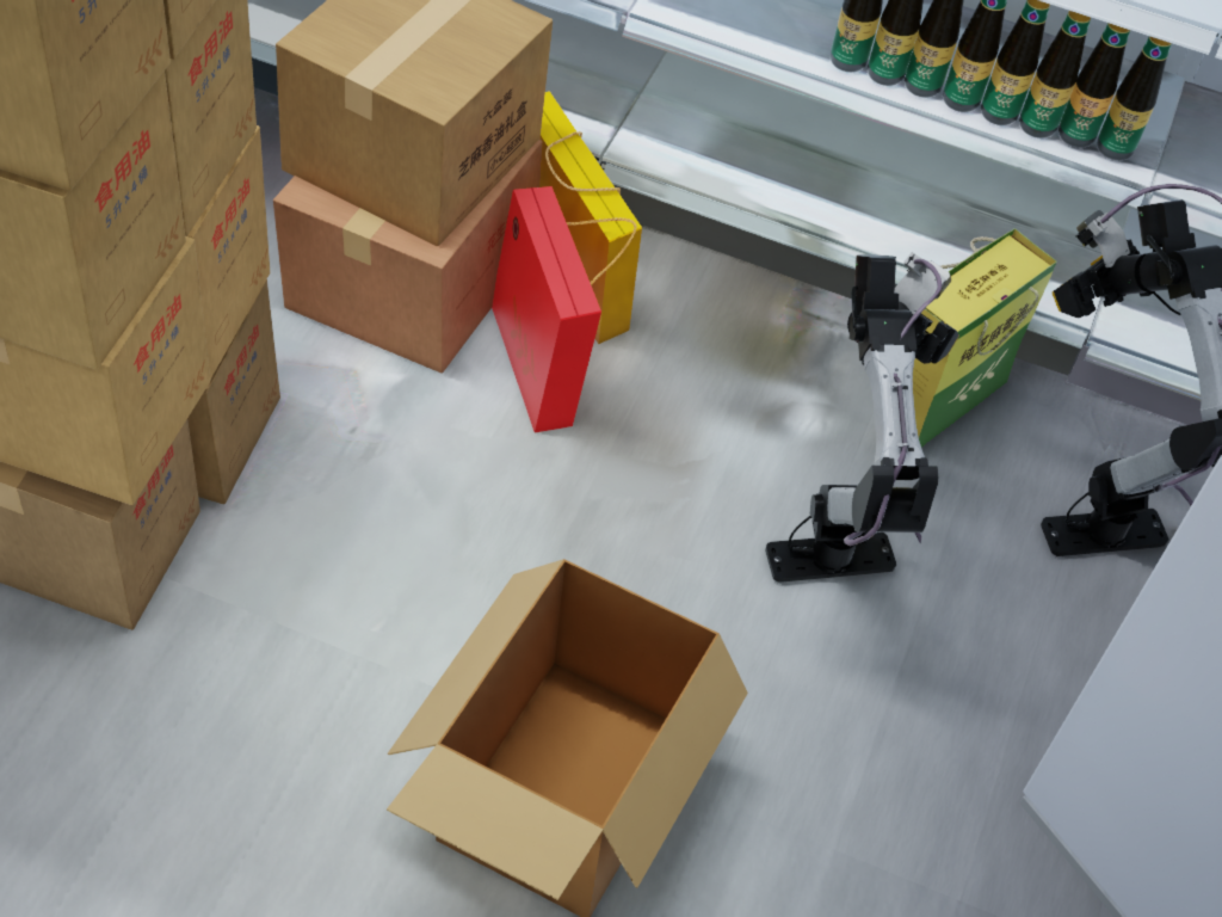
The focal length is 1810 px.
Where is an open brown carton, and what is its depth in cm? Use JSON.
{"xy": [543, 712], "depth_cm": 261.8}
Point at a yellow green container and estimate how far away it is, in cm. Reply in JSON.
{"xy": [977, 352], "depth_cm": 287.3}
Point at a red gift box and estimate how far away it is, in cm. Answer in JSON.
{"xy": [543, 330], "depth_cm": 283.6}
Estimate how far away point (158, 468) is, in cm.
253.9
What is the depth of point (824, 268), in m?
3.171
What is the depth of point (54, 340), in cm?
217.1
